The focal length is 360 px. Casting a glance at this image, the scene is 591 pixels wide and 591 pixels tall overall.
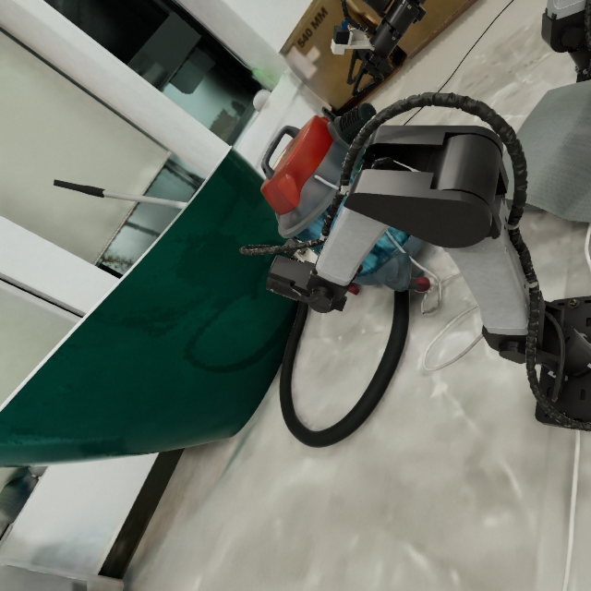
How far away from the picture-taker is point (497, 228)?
0.308 m

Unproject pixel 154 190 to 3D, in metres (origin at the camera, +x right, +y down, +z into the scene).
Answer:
(-0.770, -0.573, 1.948)

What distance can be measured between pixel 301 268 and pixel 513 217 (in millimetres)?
322

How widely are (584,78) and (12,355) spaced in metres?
2.016

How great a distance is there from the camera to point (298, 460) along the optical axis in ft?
3.007

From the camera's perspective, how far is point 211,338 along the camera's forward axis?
3.367 ft

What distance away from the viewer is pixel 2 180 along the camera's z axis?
1559mm

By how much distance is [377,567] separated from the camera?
607 mm

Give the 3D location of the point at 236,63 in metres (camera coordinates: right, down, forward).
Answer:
(-0.376, -1.489, 2.284)

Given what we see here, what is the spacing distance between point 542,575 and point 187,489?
1.213m

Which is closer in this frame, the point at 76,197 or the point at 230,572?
the point at 230,572

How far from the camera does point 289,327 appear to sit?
1.271 metres

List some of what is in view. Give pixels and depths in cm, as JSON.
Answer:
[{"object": "black vacuum hose", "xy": [372, 395], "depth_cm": 77.9}]

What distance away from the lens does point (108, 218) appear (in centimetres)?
175.9

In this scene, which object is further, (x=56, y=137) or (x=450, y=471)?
(x=56, y=137)

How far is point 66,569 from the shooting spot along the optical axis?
1.305 meters

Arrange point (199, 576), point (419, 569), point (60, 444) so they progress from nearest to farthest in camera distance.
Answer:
point (419, 569) < point (60, 444) < point (199, 576)

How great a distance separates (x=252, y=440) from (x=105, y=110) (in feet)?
5.815
